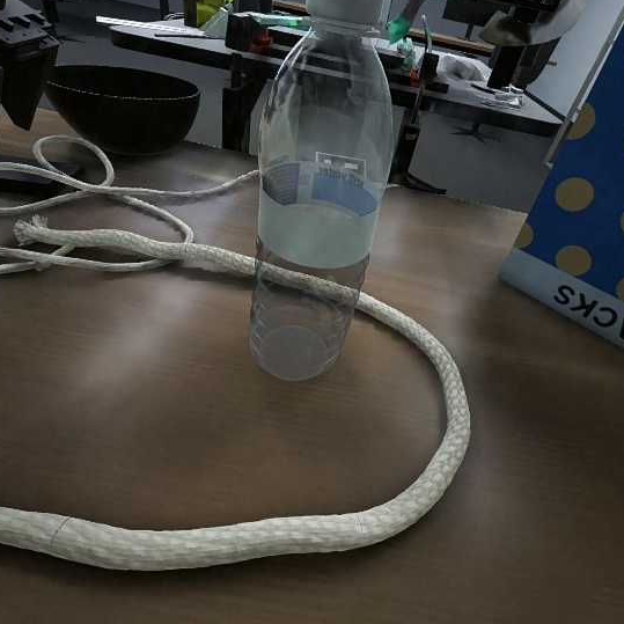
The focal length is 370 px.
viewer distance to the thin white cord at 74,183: 34.7 centimeters.
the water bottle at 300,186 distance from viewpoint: 14.5 centimeters.
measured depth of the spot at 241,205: 39.9 centimeters.
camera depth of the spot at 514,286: 35.2 centimeters.
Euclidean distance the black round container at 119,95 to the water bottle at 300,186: 50.5 centimeters.
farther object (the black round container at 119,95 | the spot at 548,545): The black round container at 119,95.
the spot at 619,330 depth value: 30.1 centimeters.
